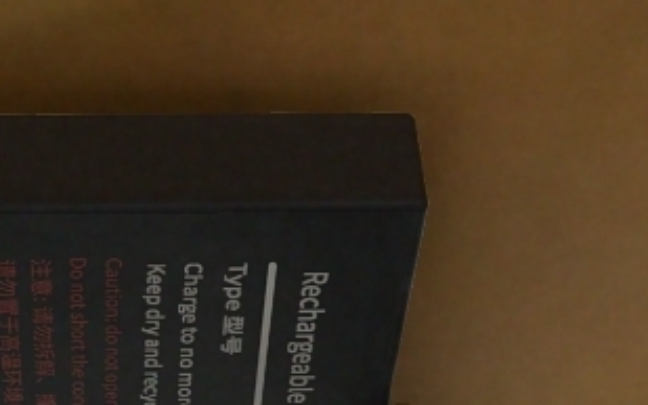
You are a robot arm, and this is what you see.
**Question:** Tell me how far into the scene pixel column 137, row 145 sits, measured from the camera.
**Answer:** Somewhere near 120 mm.

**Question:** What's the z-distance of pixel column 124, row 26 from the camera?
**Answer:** Somewhere near 129 mm.

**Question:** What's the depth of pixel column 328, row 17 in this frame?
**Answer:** 129 mm, roughly.

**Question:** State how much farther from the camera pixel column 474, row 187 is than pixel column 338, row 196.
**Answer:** Pixel column 474, row 187 sits 24 mm further back.

